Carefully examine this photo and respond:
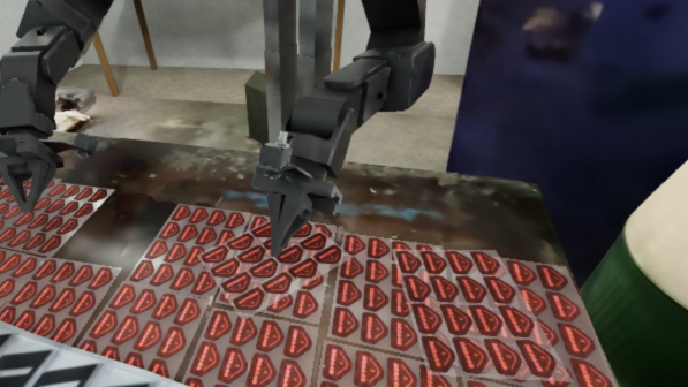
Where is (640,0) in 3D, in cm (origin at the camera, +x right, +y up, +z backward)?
(36.0, 24.7, -62.3)

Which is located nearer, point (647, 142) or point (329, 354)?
point (329, 354)

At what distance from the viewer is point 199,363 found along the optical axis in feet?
1.010

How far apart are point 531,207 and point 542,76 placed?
289mm

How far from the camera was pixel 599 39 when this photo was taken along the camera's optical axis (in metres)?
0.673

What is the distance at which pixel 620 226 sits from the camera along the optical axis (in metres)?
0.849

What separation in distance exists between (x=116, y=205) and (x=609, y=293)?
749mm

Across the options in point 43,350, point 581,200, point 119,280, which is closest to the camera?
point 43,350

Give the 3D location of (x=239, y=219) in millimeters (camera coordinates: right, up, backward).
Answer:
(-162, -39, -486)

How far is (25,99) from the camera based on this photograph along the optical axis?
41.3 centimetres

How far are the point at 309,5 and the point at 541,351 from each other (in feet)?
2.270

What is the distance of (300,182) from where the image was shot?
420 mm

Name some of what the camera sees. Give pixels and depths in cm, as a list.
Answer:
- red sticker sheet (237, 280): 39.5 cm

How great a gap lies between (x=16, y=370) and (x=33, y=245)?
20.6cm

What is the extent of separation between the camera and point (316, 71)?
82.1 centimetres

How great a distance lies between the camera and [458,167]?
985mm

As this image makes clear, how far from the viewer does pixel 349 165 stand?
0.629 meters

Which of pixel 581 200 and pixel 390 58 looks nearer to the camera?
pixel 390 58
